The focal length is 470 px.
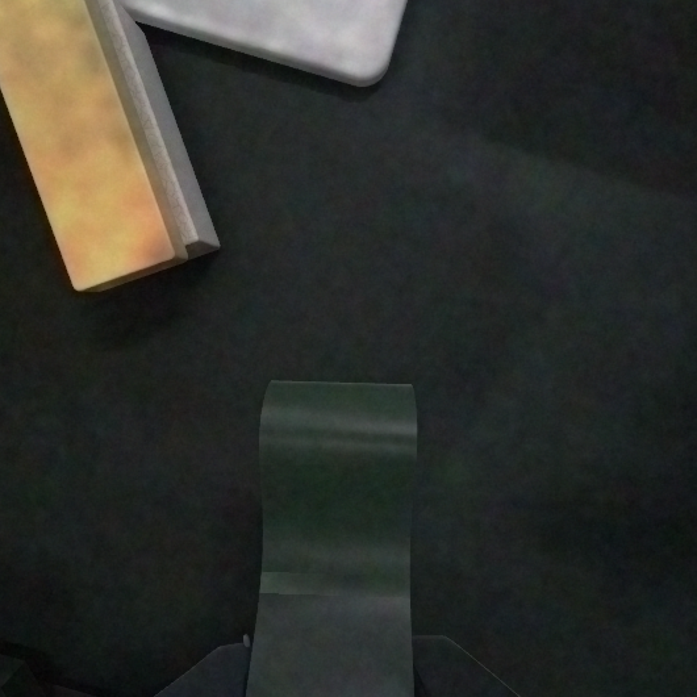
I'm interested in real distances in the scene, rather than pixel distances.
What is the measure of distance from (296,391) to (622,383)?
4.91 inches

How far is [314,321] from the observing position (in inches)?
5.82

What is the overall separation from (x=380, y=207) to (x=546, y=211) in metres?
0.05

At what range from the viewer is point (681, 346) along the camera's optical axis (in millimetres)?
146

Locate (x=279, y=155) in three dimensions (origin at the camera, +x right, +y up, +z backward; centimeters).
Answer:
(-2.1, 6.0, -14.2)

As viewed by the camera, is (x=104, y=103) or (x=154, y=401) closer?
(x=104, y=103)

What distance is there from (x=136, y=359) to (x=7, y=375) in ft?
0.14

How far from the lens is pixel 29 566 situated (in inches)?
6.28

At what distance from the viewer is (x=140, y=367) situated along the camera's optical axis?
151mm

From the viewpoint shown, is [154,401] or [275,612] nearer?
[275,612]

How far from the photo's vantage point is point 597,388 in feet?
0.48

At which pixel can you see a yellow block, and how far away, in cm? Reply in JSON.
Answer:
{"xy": [119, 179], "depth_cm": 11.2}

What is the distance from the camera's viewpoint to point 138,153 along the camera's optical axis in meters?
0.11

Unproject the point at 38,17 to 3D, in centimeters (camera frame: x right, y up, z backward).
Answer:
(-7.4, 7.9, -10.8)

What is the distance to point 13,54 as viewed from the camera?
0.11m

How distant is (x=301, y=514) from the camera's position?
0.213 feet

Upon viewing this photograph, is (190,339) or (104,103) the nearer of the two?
(104,103)

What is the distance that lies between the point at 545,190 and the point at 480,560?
0.12 meters
